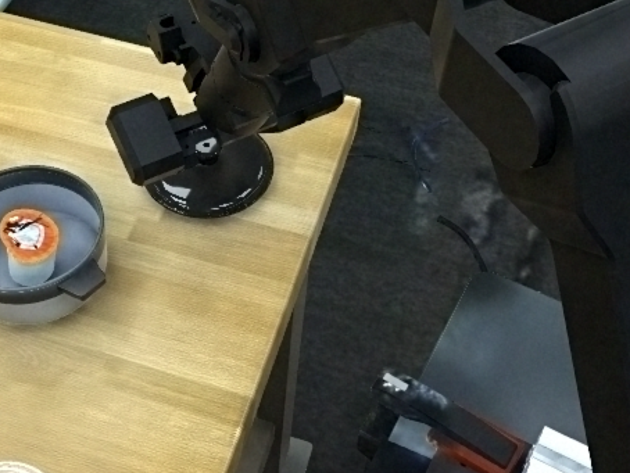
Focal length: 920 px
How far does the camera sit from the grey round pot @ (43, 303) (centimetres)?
69.6 cm
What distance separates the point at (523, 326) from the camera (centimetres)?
74.7 cm
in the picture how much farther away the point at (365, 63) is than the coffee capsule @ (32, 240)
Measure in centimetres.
125.1 cm
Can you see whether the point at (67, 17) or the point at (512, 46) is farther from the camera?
the point at (67, 17)
